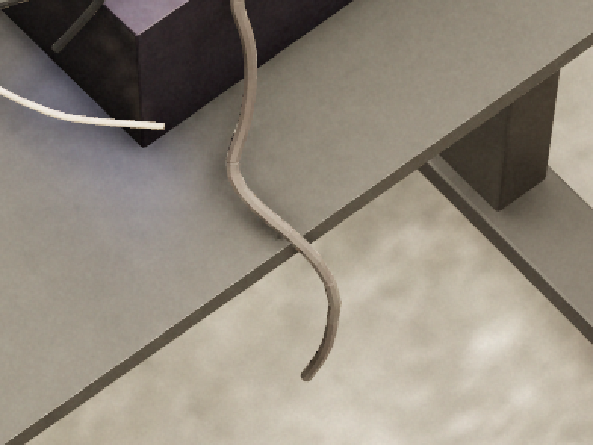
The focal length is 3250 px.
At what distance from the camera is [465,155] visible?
2.374 meters

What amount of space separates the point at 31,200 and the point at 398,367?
3.007 feet

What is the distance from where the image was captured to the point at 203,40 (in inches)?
59.34

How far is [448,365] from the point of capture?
7.916 ft

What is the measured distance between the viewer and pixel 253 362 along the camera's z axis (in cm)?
241.2

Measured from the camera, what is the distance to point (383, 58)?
156.9 cm

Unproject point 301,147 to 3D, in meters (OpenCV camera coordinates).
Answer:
(0.003, -0.035, 1.542)

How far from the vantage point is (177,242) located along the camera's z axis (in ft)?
4.964

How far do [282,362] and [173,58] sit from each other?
3.058 feet

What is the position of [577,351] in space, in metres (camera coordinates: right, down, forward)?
(0.209, 0.096, 2.421)

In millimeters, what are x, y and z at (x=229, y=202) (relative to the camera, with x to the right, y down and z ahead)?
(-31, -10, 1525)

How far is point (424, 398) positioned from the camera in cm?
239.7

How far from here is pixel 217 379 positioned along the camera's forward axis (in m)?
2.404

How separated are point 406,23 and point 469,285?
2.909 ft

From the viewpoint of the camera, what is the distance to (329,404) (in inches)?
94.21
